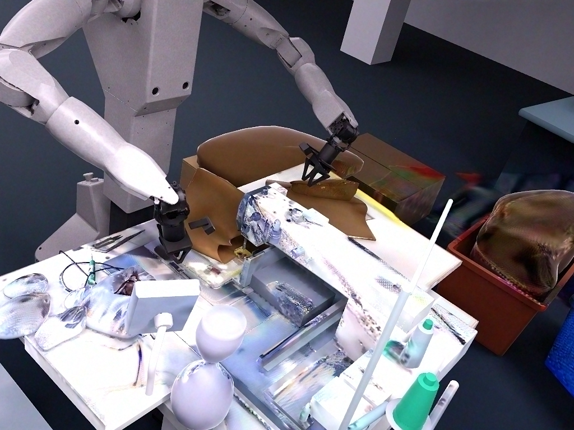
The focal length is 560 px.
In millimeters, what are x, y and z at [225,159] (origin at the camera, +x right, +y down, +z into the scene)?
(-288, -257, 2621)

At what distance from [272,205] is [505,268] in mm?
1660

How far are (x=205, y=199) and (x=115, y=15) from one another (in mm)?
597

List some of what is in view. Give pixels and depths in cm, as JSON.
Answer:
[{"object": "sewing machine", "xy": [373, 288], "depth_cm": 139.7}, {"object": "monitor", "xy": [166, 302], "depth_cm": 122.1}]

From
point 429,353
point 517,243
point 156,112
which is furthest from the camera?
point 517,243

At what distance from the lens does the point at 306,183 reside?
2.082m

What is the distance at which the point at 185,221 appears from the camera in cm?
172.3

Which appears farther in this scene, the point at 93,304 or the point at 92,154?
the point at 93,304

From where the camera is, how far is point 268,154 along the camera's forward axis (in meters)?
2.671

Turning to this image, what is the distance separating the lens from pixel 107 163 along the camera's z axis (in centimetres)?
127.6

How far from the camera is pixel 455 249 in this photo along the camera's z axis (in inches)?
115.05

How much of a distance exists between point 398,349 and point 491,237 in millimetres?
1670

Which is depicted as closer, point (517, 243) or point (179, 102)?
point (179, 102)

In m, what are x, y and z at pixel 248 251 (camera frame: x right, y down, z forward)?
(-0.122, 0.114, 1.770)

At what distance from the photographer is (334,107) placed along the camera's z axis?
187.7 cm

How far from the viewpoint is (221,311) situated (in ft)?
3.923

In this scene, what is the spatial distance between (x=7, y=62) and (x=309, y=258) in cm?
83.7

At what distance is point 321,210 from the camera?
2064 millimetres
